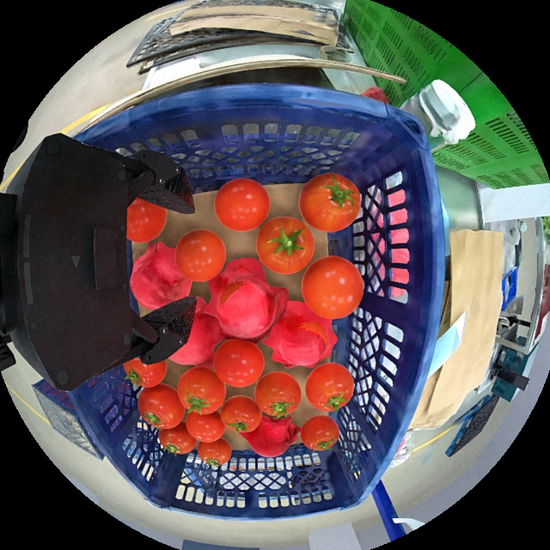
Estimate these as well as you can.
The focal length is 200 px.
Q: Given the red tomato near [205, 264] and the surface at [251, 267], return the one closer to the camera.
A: red tomato near [205, 264]
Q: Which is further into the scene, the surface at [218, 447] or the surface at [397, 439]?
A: surface at [218, 447]
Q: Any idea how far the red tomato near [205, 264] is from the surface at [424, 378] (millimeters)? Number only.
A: 226
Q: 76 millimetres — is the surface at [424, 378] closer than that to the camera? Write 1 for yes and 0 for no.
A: 0
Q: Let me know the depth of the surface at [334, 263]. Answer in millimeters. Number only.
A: 199
